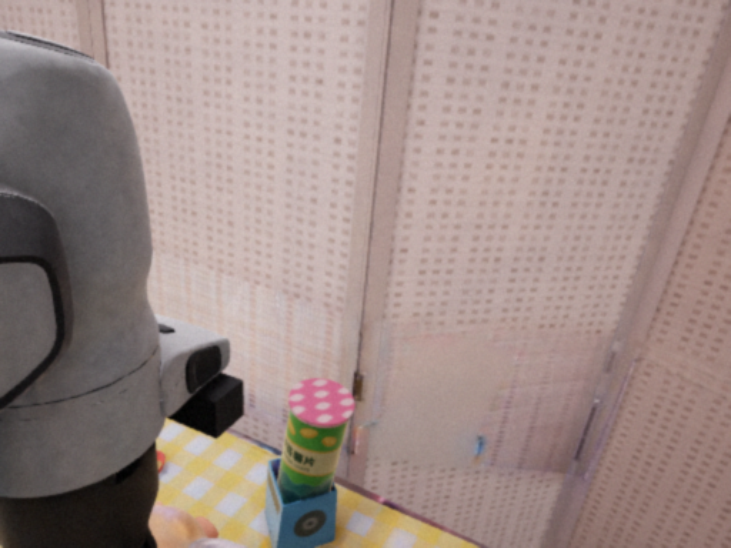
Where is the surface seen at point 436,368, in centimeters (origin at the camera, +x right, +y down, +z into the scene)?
(11.2, 15.0, 78.7)

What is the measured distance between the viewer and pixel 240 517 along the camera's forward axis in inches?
24.87

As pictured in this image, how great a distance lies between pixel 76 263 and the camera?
0.592ft

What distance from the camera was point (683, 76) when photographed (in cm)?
68.4

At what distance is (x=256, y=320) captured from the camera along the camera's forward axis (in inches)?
31.86

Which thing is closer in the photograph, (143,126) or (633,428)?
(143,126)

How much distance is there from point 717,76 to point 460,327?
0.500 m

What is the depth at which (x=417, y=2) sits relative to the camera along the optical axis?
21.77 inches

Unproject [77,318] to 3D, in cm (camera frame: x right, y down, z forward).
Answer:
(-10.9, 1.7, 18.8)

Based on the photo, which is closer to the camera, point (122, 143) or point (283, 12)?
point (122, 143)

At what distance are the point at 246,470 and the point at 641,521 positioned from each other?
0.757 metres

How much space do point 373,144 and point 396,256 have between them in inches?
6.14

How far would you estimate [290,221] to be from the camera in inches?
28.09

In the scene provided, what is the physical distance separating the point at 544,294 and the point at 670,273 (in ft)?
0.692

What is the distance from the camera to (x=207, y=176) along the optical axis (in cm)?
75.5

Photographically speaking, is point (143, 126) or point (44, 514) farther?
point (143, 126)

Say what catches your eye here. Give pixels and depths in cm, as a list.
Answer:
- green can [317, 460]: 53.4 cm
- blue box [319, 524]: 59.0 cm

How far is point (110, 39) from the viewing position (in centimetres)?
75.3
